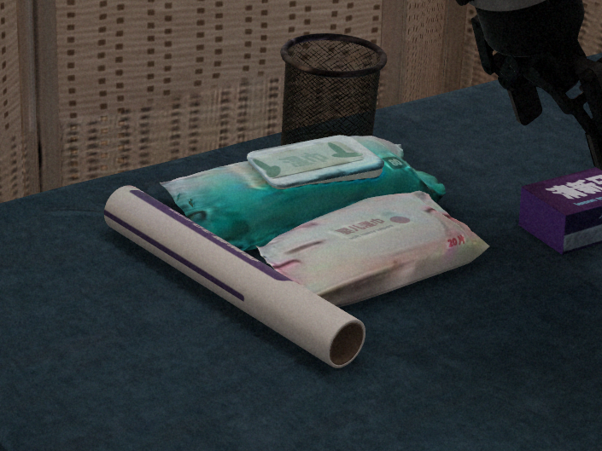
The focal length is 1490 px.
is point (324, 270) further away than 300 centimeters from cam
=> No
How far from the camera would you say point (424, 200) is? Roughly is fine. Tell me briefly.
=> Estimated at 121 centimeters.
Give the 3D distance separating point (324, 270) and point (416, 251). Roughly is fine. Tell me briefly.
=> About 8 centimeters.
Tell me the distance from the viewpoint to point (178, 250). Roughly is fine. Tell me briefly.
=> Maybe 110 centimeters.
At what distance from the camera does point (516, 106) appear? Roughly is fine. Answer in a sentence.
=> The camera is 118 centimeters from point (516, 106).
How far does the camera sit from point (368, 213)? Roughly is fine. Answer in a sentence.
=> It's 116 centimeters away.
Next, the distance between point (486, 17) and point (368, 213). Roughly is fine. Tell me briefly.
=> Straight line: 19 centimeters.
